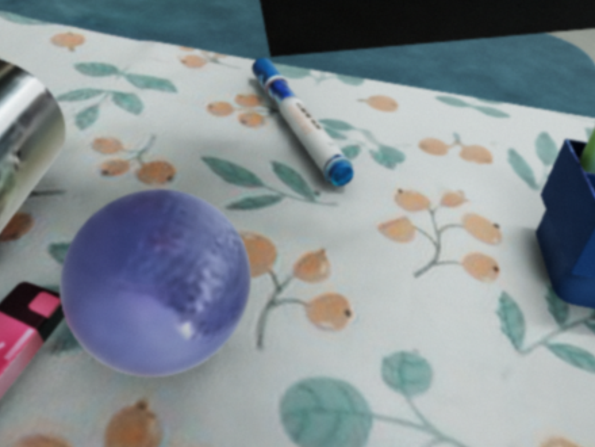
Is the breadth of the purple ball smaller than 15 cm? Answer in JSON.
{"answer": true}
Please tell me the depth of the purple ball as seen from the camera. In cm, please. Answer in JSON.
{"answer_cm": 17.4}
